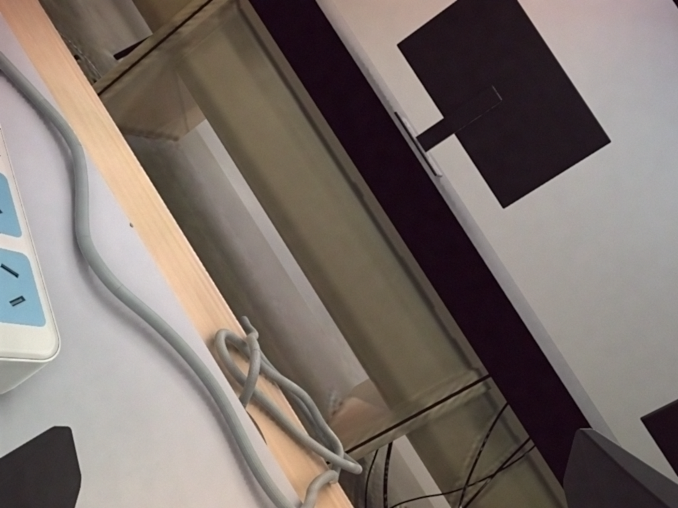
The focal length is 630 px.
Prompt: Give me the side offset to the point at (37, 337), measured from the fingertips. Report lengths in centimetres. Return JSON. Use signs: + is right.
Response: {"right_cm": -10.9}

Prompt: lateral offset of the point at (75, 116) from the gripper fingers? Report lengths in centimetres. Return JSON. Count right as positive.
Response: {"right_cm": -18.9}

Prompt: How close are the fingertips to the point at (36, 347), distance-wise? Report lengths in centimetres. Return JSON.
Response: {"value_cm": 16.0}

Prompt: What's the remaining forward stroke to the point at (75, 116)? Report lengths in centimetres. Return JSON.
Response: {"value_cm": 36.9}

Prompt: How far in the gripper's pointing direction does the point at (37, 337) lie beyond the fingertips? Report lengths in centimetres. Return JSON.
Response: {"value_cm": 11.1}

